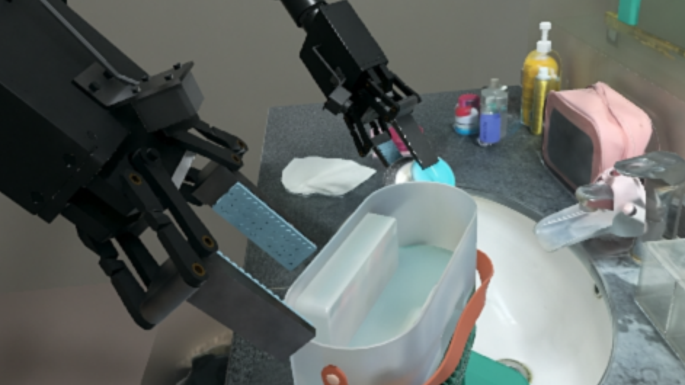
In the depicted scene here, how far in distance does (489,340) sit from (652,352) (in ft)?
1.074

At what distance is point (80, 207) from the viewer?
0.246 meters

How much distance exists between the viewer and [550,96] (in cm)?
101.0

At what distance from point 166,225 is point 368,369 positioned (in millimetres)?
154

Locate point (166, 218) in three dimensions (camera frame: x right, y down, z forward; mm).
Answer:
(-71, 10, 245)

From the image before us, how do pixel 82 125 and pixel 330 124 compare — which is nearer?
pixel 82 125

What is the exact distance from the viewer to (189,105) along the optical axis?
260 mm

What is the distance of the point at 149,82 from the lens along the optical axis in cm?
26.9

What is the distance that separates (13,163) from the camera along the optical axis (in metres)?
0.233

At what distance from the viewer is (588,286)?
86.5cm

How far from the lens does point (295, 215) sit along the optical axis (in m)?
0.981

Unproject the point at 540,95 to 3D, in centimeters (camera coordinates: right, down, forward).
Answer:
(37.1, -18.3, 114.9)

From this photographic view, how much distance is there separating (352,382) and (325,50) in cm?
45.8

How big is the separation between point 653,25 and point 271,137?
2.410 ft

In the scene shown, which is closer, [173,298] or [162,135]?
[173,298]

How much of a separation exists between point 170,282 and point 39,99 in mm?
86

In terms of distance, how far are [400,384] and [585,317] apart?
61.0cm

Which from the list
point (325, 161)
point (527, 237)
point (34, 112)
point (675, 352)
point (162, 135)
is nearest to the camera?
point (34, 112)

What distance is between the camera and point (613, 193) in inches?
29.85

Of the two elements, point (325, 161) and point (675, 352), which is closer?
point (675, 352)

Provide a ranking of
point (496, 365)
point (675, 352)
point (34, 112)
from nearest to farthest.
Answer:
point (34, 112) < point (675, 352) < point (496, 365)

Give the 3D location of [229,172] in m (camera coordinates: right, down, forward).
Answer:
(-0.061, -0.011, 0.326)

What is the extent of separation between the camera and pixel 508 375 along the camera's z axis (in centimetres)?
88.6
